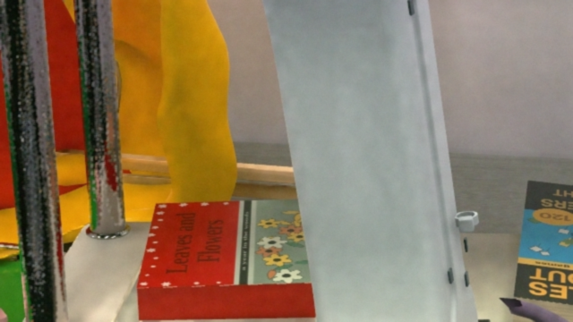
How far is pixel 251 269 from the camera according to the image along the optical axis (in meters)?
0.78

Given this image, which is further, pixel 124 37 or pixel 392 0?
pixel 124 37

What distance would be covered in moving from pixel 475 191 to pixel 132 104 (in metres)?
0.35

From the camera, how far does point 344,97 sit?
1.470 ft

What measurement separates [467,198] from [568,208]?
310 mm

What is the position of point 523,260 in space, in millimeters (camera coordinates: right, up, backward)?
(145, -61, -774)

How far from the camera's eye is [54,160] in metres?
0.71

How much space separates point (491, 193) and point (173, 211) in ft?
1.34

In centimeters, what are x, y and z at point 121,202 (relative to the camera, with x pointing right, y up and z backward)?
(-11.6, -2.9, -88.8)

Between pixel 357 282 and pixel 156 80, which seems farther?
pixel 156 80

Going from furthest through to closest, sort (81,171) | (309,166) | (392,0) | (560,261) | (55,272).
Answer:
(81,171) > (560,261) > (55,272) > (309,166) > (392,0)

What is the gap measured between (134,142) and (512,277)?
519mm

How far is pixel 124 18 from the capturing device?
1.21 metres

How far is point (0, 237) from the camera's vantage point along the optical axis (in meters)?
1.05

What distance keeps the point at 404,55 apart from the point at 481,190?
30.14 inches

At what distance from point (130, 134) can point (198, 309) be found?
500mm

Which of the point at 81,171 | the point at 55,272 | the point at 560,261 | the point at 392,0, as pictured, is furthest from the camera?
the point at 81,171

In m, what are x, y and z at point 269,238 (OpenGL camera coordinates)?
(-0.011, -0.051, -0.826)

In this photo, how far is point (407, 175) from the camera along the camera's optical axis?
1.479 ft

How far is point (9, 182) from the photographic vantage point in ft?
3.57

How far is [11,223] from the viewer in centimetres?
107.6

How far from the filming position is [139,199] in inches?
44.19
